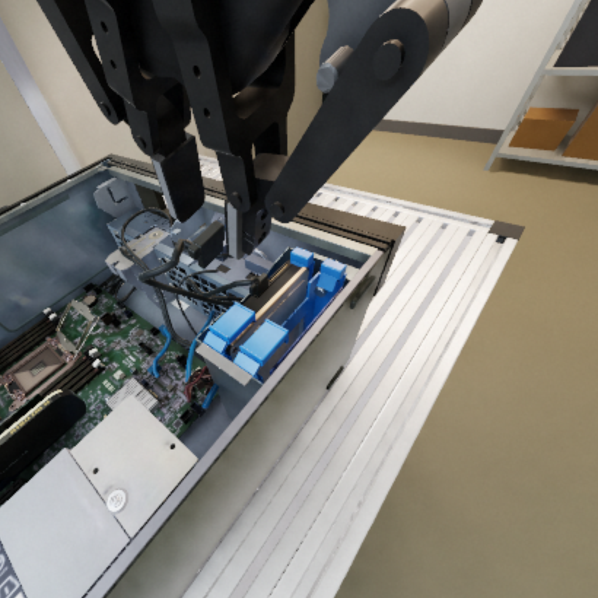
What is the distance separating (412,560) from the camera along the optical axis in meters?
0.836

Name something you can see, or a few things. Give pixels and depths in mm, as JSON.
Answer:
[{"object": "black wire", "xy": [175, 257], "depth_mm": 150}, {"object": "graphics card", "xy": [3, 442], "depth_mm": 172}]

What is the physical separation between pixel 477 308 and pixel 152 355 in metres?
0.436

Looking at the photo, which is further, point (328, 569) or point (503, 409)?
point (503, 409)

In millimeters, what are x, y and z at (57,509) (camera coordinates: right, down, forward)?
(-118, 104, 96)

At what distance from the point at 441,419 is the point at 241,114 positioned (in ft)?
4.297

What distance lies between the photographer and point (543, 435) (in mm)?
1166

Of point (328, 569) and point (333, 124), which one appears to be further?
point (328, 569)

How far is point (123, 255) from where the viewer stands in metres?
0.335

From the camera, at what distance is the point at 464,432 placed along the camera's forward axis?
1.141 m

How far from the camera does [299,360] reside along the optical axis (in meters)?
0.173

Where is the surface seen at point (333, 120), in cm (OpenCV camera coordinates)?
(0.4, -3.8, 7.3)

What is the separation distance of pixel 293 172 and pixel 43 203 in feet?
1.393

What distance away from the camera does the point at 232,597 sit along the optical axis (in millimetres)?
192

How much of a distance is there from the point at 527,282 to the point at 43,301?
6.533 feet

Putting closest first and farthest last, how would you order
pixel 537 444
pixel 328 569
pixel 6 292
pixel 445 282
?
pixel 328 569
pixel 6 292
pixel 445 282
pixel 537 444

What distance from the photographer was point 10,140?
580mm

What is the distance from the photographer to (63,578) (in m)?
0.080
